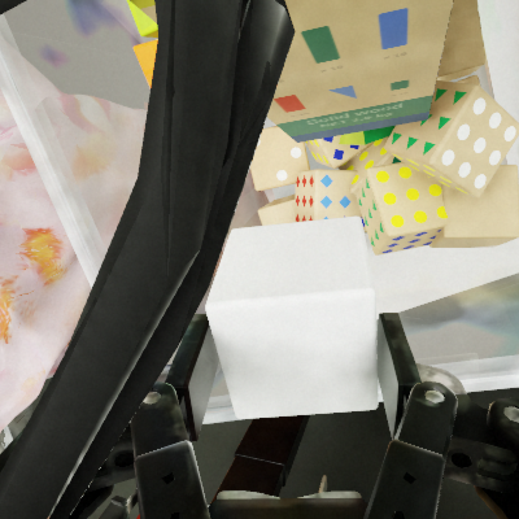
For my lab report, what is the width of the white puzzle cube seen at (323, 344)? Report lengths in cm.

5

Depth of the white puzzle cube seen at (323, 344) from the viewer? Report lengths in cm.

15

